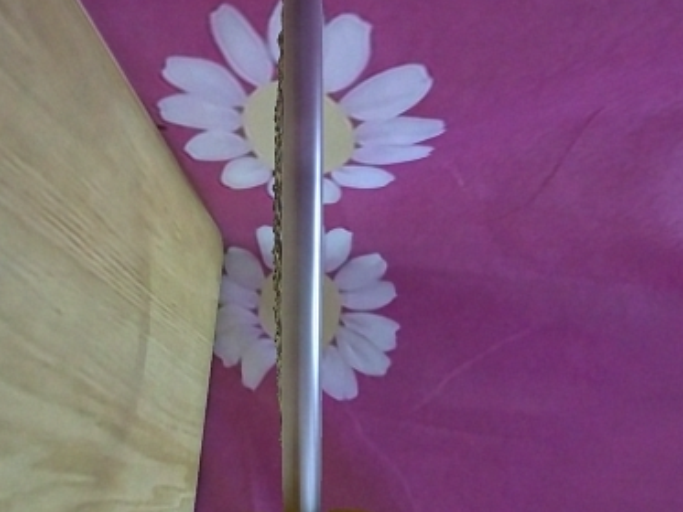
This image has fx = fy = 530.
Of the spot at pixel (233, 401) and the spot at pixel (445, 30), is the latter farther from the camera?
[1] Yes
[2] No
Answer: 2
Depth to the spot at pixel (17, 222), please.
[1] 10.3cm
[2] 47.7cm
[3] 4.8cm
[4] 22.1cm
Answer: 4
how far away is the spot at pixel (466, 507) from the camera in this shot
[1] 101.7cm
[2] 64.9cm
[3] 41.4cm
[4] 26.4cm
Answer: 3
